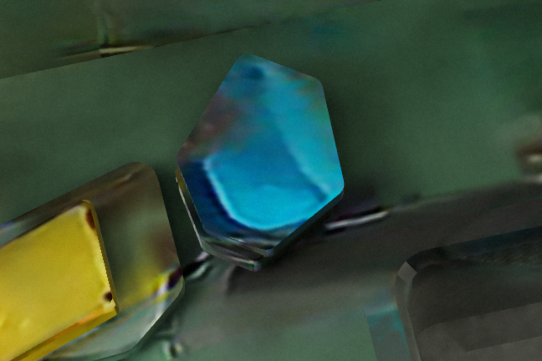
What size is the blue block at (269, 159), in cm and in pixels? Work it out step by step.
True size ≈ 13.1 cm
Edges: (210, 254), (319, 80)
Size in the image = sqrt((319 - 210)^2 + (254 - 80)^2) = 205 px
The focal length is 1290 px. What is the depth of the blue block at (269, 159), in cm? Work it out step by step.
Depth = focal length * true size / size in the image = 1290 * 13.1 / 205 = 82.4 cm
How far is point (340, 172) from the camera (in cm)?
80.1
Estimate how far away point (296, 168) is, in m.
0.805
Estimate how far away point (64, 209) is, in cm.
81.0
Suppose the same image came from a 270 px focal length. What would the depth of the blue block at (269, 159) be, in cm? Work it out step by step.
Depth = focal length * true size / size in the image = 270 * 13.1 / 205 = 17.3 cm
